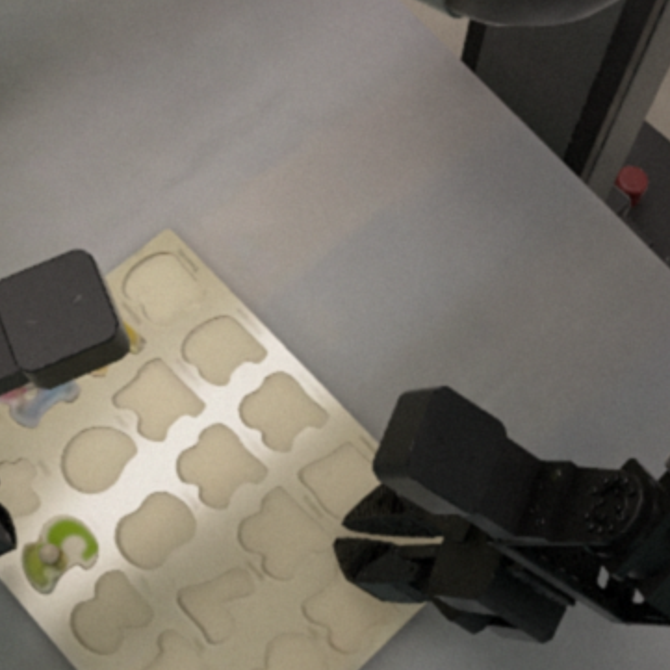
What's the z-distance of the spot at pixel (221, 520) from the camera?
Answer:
32.7in
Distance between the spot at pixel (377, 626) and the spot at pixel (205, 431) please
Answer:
6.3in
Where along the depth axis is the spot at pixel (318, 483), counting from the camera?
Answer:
33.3in
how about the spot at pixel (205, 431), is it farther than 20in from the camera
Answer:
yes
